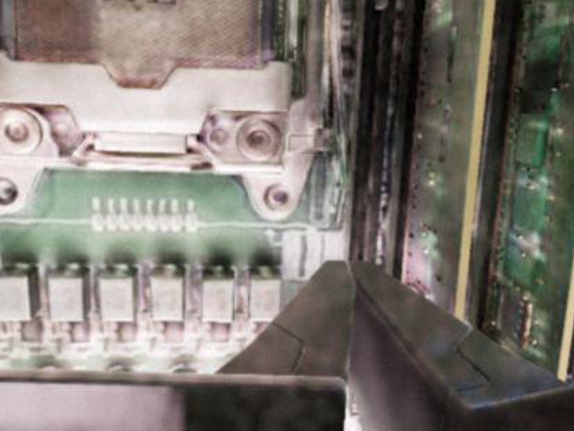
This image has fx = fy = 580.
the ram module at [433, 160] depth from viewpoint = 10.7 centimeters
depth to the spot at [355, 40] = 12.0 centimeters
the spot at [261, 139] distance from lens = 11.7 centimeters
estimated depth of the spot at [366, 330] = 8.7 centimeters
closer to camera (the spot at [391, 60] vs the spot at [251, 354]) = The spot at [251, 354]
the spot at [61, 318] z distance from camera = 12.0 centimeters
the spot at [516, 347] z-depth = 11.7 centimeters
